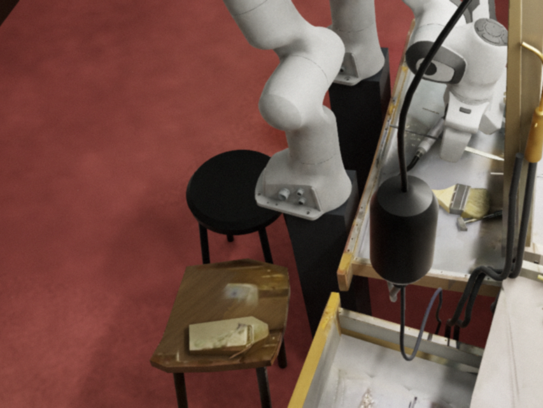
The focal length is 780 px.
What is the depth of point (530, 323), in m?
1.33
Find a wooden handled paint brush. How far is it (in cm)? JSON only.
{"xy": [460, 204], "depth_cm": 177.2}
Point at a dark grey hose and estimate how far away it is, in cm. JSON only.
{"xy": [508, 254], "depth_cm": 133.2}
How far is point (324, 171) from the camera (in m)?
1.70
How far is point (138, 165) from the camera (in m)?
3.02
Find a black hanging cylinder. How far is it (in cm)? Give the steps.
Position in the image: (407, 213)
Edge pixels: (369, 231), (436, 231)
Apparent span = 436 − 369 = 67 px
Actual span ≈ 8.4 cm
Distance = focal length × actual span / apparent span = 780 × 8.4 / 67 = 97.8 cm
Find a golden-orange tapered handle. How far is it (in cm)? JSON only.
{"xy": [538, 134], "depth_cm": 111.2}
